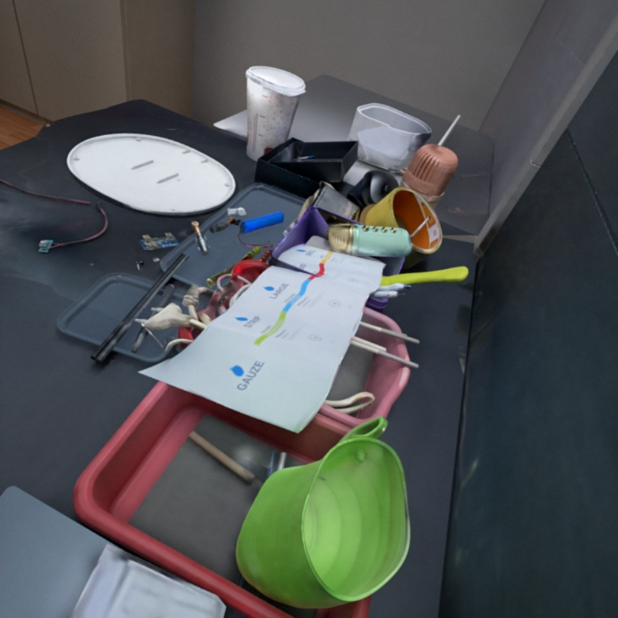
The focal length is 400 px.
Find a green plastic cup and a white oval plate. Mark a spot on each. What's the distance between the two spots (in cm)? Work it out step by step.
Green plastic cup: pixel (315, 537), depth ≈ 26.7 cm
White oval plate: pixel (187, 181), depth ≈ 57.0 cm
Difference across the image ≈ 37.7 cm
Depth difference = 57.0 - 26.7 = 30.3 cm
Straight-line distance = √(difference across the image² + depth difference²) = √(37.7² + 30.3²) = 48.4 cm
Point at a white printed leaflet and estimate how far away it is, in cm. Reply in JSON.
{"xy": [303, 339], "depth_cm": 30.4}
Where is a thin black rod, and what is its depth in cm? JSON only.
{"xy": [154, 289], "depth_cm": 38.9}
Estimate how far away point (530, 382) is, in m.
0.292
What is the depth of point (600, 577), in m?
0.164
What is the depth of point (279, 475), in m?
0.257
